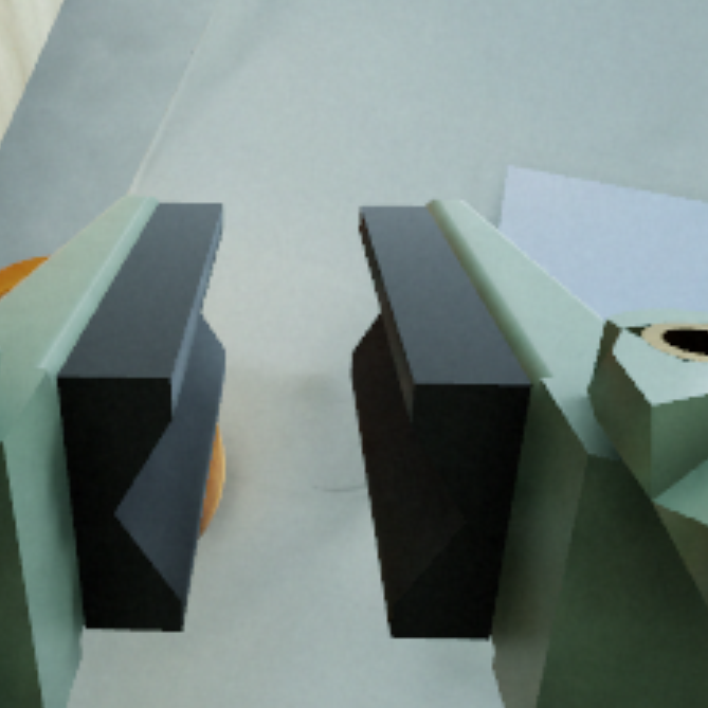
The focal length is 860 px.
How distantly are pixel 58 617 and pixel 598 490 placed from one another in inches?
1.38

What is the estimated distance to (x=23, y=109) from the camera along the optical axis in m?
1.027

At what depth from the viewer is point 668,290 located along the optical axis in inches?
17.16

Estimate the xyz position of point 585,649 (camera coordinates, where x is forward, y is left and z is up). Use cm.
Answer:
(5.0, -1.3, -1.7)

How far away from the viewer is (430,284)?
7.6 centimetres

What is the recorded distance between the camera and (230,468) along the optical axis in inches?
15.49

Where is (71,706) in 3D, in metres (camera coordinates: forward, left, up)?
(0.349, 0.123, -0.153)

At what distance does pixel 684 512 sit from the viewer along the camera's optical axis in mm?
37

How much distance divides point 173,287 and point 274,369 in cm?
34.2

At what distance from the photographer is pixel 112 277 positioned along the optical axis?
74 mm

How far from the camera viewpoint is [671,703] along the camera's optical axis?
0.052 meters

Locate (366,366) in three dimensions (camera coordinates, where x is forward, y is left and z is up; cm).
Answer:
(10.0, -0.1, -0.2)

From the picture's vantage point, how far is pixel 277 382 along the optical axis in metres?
0.411

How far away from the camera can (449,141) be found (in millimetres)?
466
